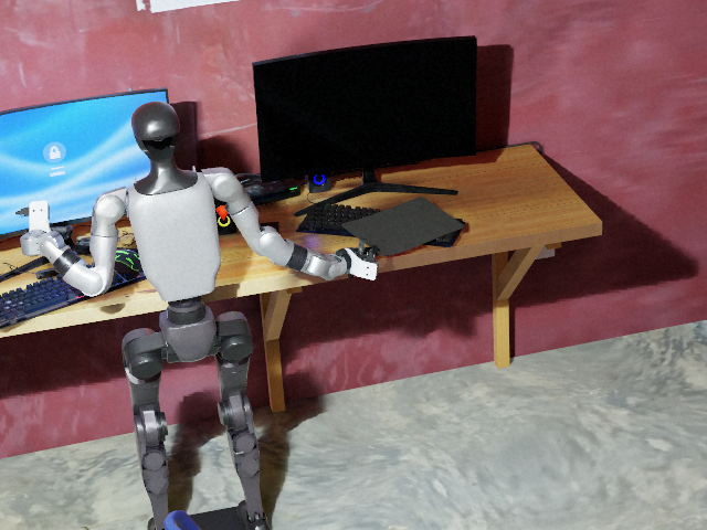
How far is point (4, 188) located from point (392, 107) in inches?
42.23

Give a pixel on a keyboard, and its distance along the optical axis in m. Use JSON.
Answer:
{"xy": [328, 223], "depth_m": 4.448}

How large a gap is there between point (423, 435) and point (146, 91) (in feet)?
4.520

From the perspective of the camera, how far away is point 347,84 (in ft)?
14.566

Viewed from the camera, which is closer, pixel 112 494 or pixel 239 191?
pixel 239 191

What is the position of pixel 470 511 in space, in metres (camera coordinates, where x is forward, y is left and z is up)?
(4.517, -0.322, -0.682)

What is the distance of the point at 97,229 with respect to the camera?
12.876 feet

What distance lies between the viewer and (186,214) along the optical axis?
392.7 cm

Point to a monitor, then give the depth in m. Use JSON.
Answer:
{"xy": [314, 128], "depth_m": 4.486}

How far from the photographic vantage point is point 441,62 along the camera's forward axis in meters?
4.451

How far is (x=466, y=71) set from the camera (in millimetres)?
4472

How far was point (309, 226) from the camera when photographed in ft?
14.561

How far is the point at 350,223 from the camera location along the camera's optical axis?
4.401 meters

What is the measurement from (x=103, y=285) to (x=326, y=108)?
883 mm

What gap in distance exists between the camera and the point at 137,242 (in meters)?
3.942

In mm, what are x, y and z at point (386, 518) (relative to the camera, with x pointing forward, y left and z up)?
(4517, -90, -700)

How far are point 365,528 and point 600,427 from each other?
2.686ft

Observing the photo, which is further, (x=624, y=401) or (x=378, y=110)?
(x=624, y=401)

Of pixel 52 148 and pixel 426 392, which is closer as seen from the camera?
pixel 52 148
